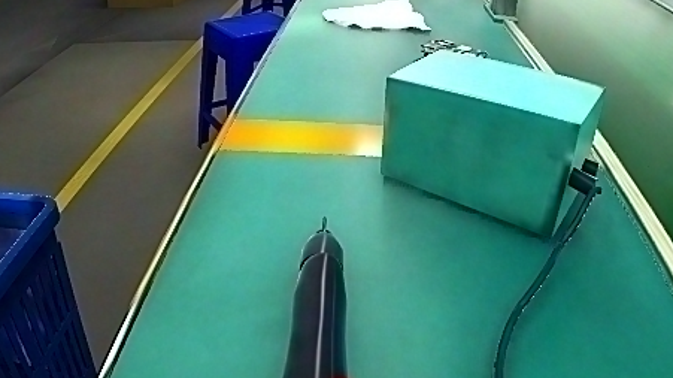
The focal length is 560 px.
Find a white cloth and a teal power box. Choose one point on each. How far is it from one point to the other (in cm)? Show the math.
White cloth: pixel (345, 17), depth ≈ 84.5 cm
Teal power box: pixel (490, 111), depth ≈ 37.3 cm
Gap across the image ≈ 23.5 cm
Depth gap = 84.5 − 37.3 = 47.2 cm
Straight-line distance = √(gap across the image² + depth gap²) = √(23.5² + 47.2²) = 52.7 cm
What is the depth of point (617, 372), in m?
0.285
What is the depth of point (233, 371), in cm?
29.5
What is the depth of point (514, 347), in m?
0.307
